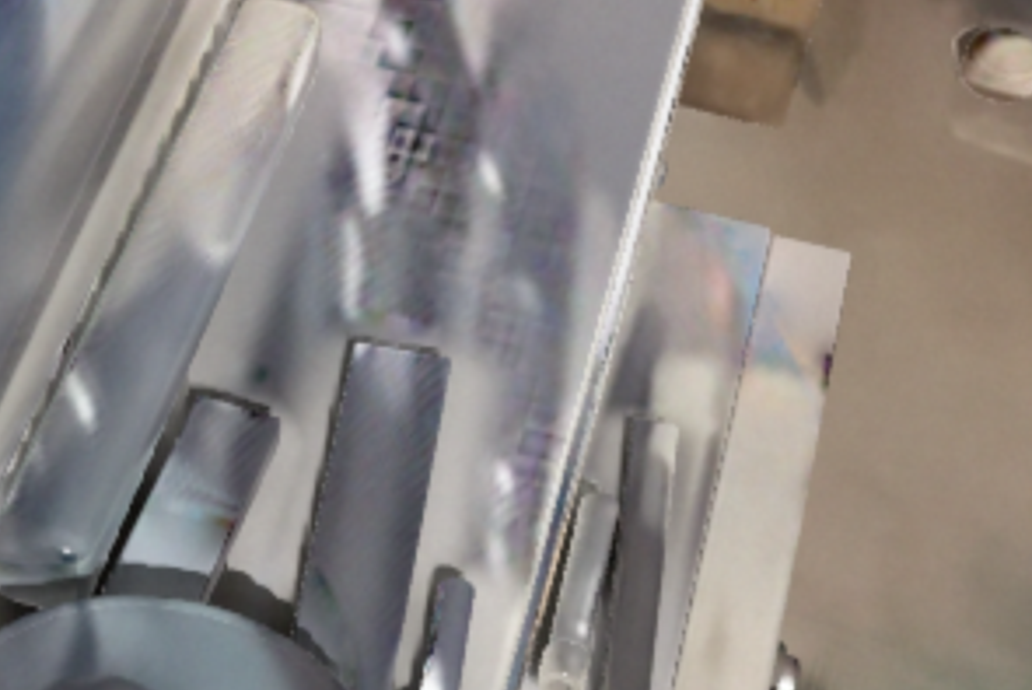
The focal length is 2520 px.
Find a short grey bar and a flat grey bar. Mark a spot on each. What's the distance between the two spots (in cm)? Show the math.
Short grey bar: at (201, 506), depth ≈ 44.2 cm
Flat grey bar: at (369, 607), depth ≈ 43.2 cm
Gap across the image ≈ 3.4 cm
Depth gap = 44.2 − 43.2 = 1.0 cm
Distance = √(gap across the image² + depth gap²) = √(3.4² + 1.0²) = 3.5 cm
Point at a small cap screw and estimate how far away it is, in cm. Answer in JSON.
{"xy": [449, 635], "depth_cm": 42.7}
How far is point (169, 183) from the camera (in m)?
0.47
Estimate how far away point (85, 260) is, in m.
0.45
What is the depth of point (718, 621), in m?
0.76
